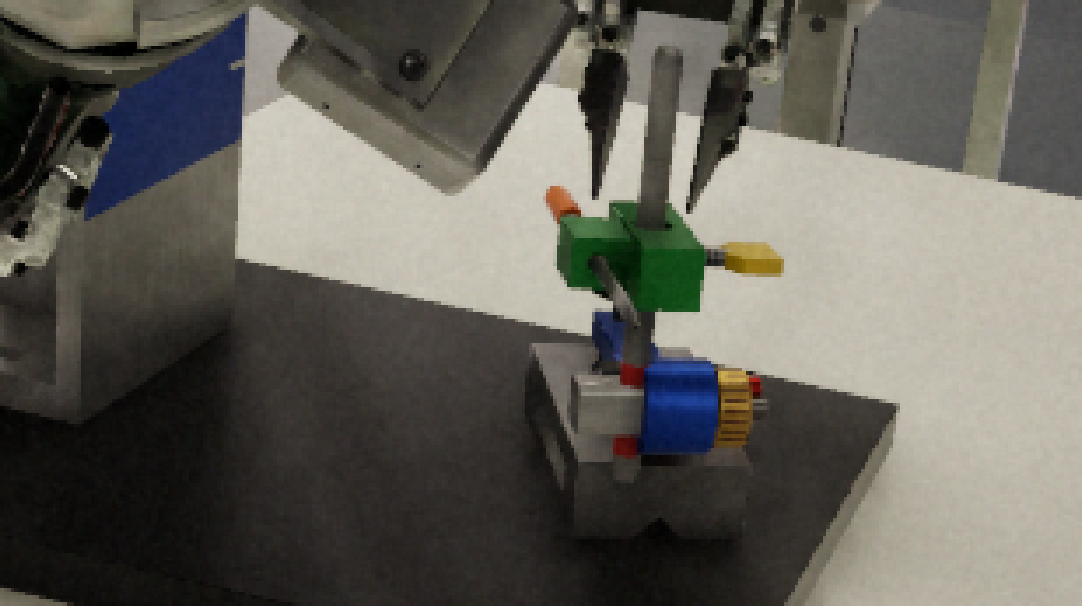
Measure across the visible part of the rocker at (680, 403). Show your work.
Physical size ≈ 3.4 cm
Edges: (675, 454), (685, 357)
Apparent size = √((685 − 675)² + (454 − 357)²) = 98 px
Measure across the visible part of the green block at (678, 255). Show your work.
Physical size ≈ 7.6 cm
Edges: (556, 255), (779, 255)
Apparent size = 779 − 556 = 223 px
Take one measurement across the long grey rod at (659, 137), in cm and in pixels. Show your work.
Physical size ≈ 6.3 cm
Edges: (649, 230), (669, 46)
Apparent size = √((669 − 649)² + (230 − 46)²) = 185 px
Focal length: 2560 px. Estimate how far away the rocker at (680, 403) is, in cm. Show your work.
Distance = focal length × physical size ÷ apparent size = 2560 × 3.4 ÷ 98 = 88.8 cm
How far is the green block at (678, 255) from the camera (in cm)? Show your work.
Distance = focal length × physical size ÷ apparent size = 2560 × 7.6 ÷ 223 = 87.2 cm
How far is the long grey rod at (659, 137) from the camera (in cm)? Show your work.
Distance = focal length × physical size ÷ apparent size = 2560 × 6.3 ÷ 185 = 87.2 cm
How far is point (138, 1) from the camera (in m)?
0.447
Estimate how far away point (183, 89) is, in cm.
96.1
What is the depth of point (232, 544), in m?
0.878
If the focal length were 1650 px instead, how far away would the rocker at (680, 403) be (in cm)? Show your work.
Distance = focal length × physical size ÷ apparent size = 1650 × 3.4 ÷ 98 = 57.2 cm
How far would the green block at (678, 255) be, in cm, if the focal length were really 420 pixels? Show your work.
Distance = focal length × physical size ÷ apparent size = 420 × 7.6 ÷ 223 = 14.3 cm
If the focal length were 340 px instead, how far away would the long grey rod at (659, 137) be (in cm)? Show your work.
Distance = focal length × physical size ÷ apparent size = 340 × 6.3 ÷ 185 = 11.6 cm
